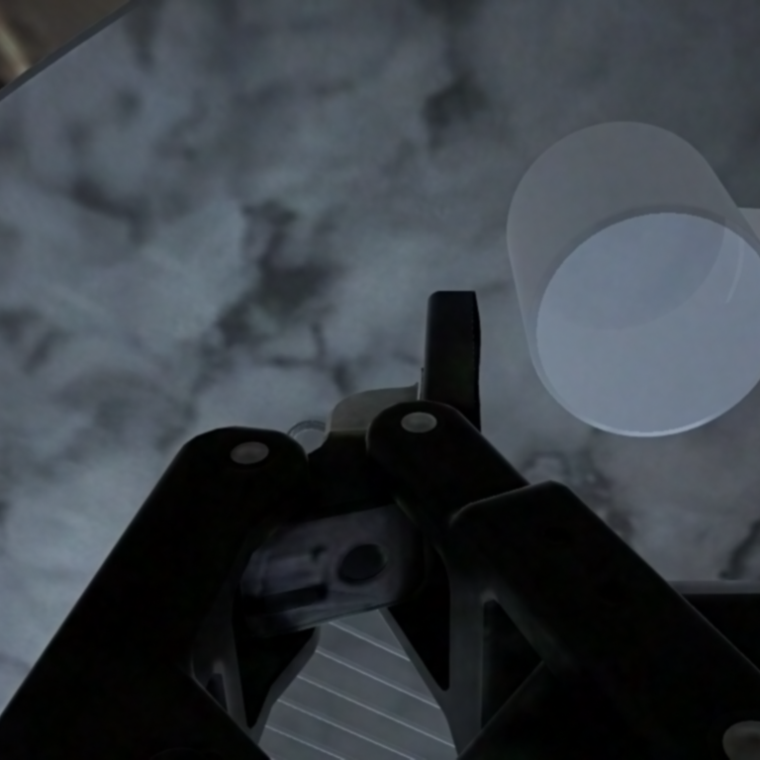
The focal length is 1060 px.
In the plane normal to the approach direction, the tool must move to align with the point at (342, 81) by 0.05 m left and 0.03 m up.
From the wrist cam's viewpoint, getting the tool on the small translucent scoop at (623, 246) means going up.
Measured left/right from the fingertips, the point at (88, 70) sits 0.10 m left.
Aligning the fingers with the point at (88, 70), as seen in the wrist camera, takes a vertical move of 0.03 m up.
The distance from the fingertips to the point at (141, 308) is 0.11 m.
